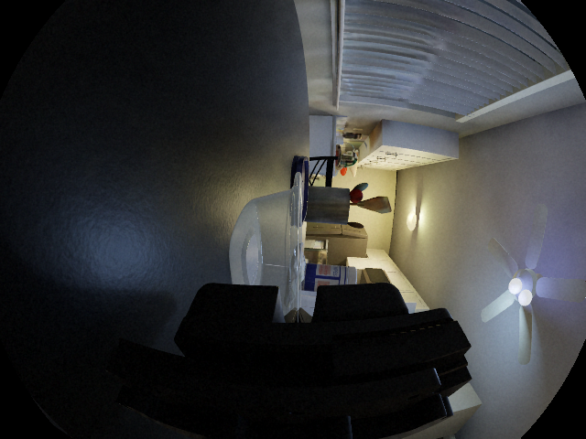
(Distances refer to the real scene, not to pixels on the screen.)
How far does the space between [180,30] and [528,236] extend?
6.669 ft

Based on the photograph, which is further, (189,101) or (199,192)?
(199,192)

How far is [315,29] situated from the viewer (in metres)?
0.709

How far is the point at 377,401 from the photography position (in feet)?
0.076

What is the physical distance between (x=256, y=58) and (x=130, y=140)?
20.0cm

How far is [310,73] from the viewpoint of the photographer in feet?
3.834

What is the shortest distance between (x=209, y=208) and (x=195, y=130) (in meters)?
0.058

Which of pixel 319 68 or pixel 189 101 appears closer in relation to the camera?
pixel 189 101

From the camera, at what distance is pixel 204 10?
0.093 meters

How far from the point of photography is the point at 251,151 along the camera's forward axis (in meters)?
0.229

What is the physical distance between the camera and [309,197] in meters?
0.726

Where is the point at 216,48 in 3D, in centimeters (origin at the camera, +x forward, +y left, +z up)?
(12.3, 5.8, 13.0)

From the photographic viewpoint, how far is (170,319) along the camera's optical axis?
10.9 cm

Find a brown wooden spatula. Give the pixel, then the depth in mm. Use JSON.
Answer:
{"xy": [383, 203], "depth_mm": 667}

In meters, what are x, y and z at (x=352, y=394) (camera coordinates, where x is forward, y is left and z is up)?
(0.024, -0.009, -0.026)

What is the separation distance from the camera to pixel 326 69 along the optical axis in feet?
3.614

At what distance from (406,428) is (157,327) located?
125mm

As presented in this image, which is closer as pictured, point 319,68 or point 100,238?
point 100,238

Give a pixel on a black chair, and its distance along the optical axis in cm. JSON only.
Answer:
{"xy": [330, 178], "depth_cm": 152.1}
